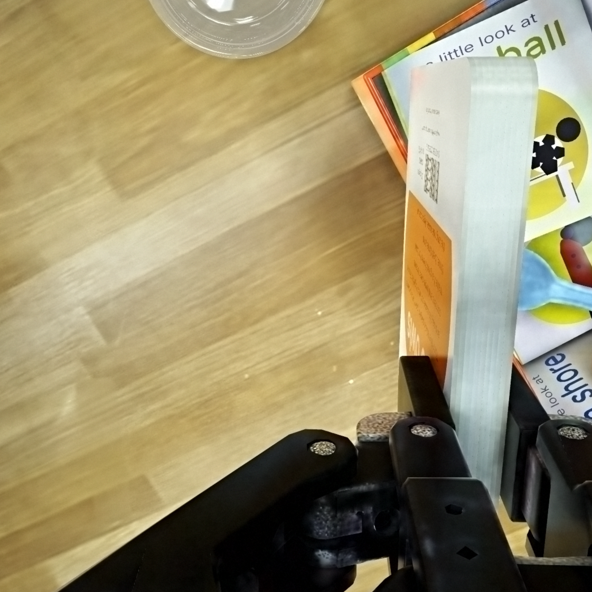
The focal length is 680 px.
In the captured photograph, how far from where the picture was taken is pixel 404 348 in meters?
0.215

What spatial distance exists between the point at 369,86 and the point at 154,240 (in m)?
0.163

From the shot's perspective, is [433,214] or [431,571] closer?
[431,571]

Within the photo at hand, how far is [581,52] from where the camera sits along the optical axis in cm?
30.2

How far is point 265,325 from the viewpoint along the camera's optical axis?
383 mm

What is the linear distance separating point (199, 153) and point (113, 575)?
0.294 meters

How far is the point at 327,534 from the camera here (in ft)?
0.388

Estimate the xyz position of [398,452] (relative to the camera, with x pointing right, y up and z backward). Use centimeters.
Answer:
(1.7, -2.6, -11.4)

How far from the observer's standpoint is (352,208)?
1.192 feet

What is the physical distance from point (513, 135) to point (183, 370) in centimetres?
29.8

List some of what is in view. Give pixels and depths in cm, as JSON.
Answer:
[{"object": "white book", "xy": [458, 279], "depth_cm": 13.2}]

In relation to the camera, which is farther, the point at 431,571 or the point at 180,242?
the point at 180,242

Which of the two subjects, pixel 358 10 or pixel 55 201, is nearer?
pixel 358 10

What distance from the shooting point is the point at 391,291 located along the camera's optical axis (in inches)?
14.78

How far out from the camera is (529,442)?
0.131 meters

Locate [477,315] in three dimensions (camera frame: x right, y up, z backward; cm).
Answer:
(3.5, -0.4, -13.3)

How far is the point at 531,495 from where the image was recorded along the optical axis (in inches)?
5.07

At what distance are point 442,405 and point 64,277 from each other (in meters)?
0.289
